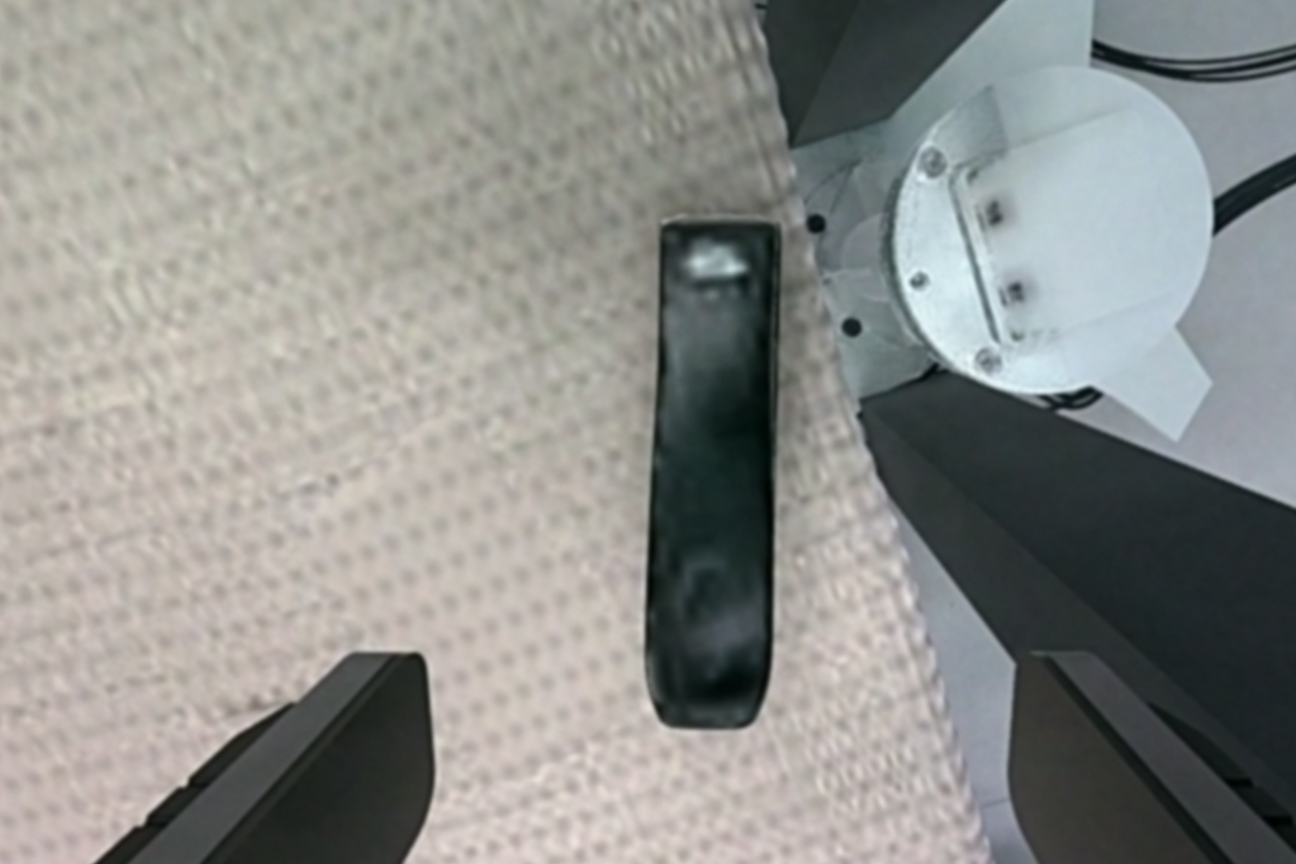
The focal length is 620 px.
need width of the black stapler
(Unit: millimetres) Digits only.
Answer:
27
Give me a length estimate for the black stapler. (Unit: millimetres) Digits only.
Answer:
113
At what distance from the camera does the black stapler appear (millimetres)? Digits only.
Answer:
131
